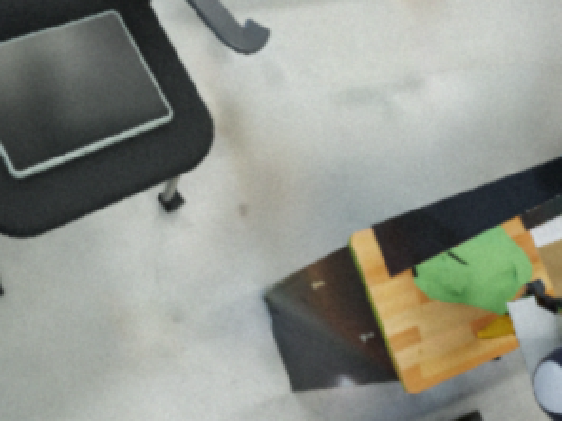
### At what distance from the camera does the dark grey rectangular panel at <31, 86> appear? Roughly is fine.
That's 1.0 metres.

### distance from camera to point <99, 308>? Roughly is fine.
Roughly 1.4 metres.

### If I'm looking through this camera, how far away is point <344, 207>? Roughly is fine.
I'd say 1.8 metres.

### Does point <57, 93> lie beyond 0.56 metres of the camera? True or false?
true

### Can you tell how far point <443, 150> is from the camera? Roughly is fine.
Depth: 2.0 metres.

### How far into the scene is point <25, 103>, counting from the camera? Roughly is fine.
I'd estimate 1.0 metres.

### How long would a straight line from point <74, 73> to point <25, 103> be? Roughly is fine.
My estimate is 0.1 metres.

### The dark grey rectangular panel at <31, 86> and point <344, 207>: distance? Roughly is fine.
Estimated: 1.0 metres.

